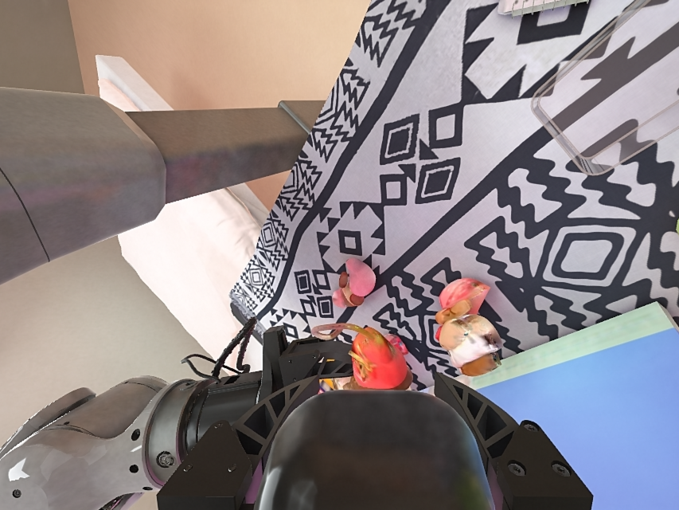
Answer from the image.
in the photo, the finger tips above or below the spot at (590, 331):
below
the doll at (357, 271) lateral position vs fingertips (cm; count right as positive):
-3.4
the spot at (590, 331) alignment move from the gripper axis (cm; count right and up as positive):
(+28.6, -4.8)
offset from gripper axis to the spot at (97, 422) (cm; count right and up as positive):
(-22.2, -5.7)
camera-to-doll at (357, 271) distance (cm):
50.5
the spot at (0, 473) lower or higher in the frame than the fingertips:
lower
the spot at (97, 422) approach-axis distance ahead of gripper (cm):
3.2
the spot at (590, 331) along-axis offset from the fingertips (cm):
18.2
